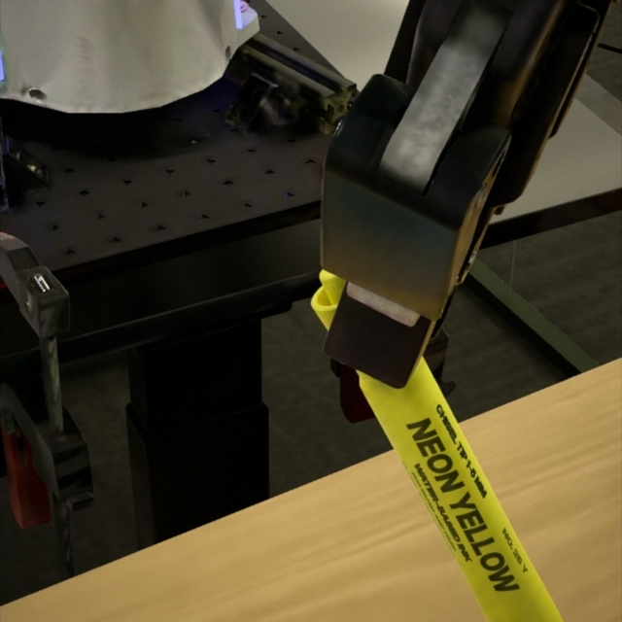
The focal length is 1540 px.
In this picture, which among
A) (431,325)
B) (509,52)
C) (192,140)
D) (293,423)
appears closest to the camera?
(509,52)

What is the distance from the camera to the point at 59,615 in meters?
0.631

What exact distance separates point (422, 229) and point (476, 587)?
15.4cm

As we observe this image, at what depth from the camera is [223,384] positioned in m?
0.938

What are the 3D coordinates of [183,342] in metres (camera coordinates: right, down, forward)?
(-0.075, 0.019, 0.905)

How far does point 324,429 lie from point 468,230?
1.601 m

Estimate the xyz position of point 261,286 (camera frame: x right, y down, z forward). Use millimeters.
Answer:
(-26, -13, 805)

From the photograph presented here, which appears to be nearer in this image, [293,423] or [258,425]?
[258,425]

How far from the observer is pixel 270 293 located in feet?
2.655

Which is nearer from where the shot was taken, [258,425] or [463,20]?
[463,20]

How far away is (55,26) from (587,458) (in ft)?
1.221

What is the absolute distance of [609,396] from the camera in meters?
0.744

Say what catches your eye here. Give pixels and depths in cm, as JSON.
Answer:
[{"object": "yellow highlighter", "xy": [466, 536], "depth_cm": 38.6}]

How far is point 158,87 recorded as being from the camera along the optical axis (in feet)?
2.825

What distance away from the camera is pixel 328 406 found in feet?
6.241

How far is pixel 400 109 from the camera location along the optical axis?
0.889ft

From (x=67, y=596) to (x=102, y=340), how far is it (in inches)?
6.82

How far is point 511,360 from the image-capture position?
197.7 centimetres
